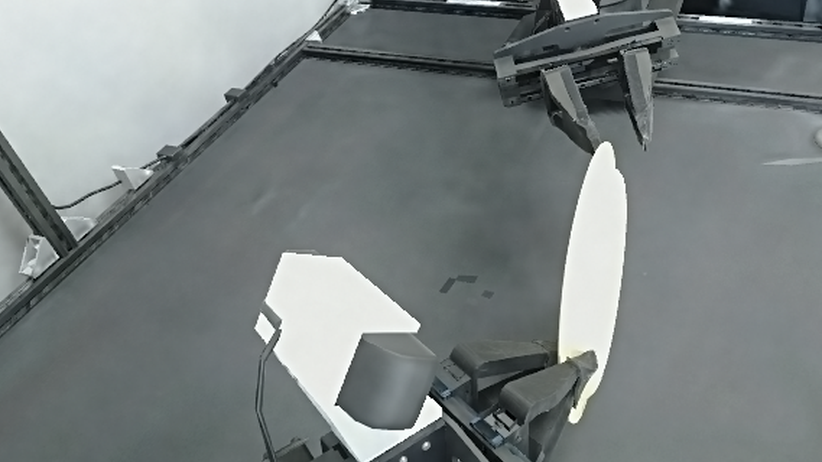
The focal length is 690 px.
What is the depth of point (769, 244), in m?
0.63
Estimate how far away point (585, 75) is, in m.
0.56
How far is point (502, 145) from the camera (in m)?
0.79
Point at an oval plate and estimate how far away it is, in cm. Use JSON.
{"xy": [608, 218], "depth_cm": 40.1}
